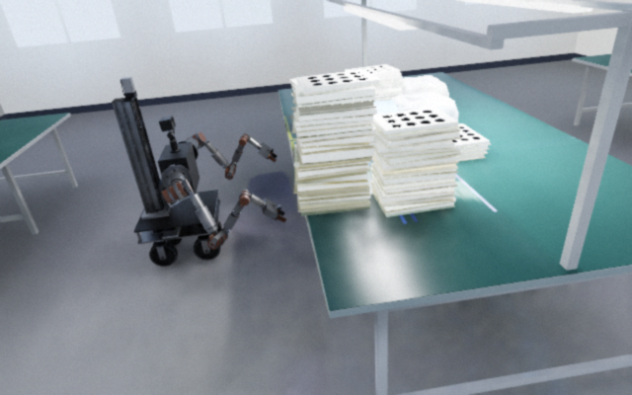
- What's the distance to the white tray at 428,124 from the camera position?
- 5.8 ft
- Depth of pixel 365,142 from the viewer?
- 6.1 ft
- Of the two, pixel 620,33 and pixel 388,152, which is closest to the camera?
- pixel 620,33
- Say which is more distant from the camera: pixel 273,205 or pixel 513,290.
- pixel 273,205
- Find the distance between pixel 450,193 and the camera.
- 6.2 ft
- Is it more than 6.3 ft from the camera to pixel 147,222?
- yes
